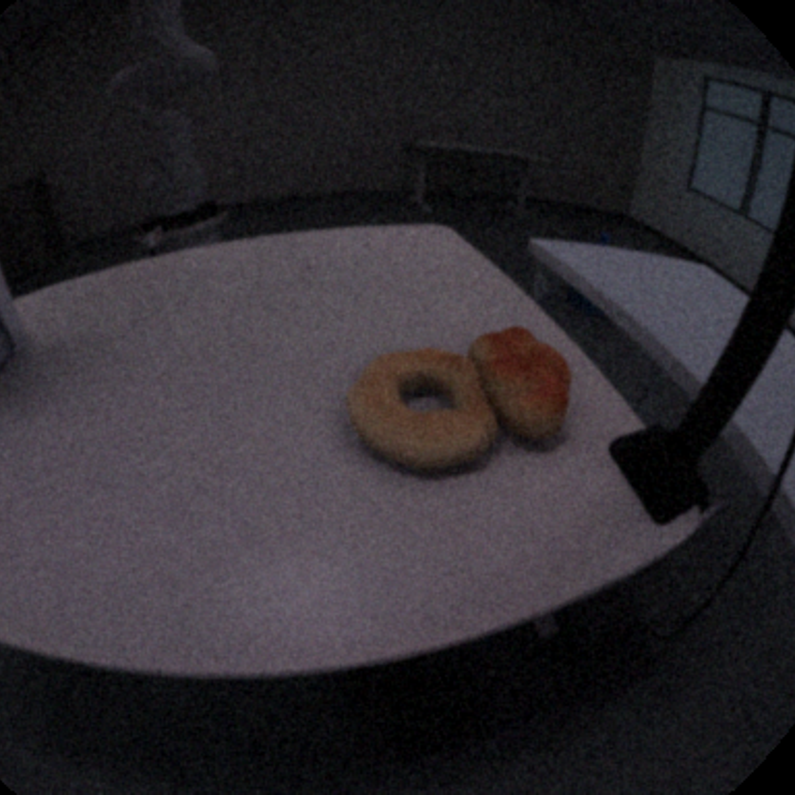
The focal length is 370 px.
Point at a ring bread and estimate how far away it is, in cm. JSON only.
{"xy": [446, 437], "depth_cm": 20.9}
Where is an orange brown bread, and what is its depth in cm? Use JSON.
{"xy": [524, 367], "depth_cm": 23.1}
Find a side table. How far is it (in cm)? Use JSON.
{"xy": [692, 324], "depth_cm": 38.5}
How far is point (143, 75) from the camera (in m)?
0.439
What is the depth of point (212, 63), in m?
0.483
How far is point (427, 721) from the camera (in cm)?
32.5
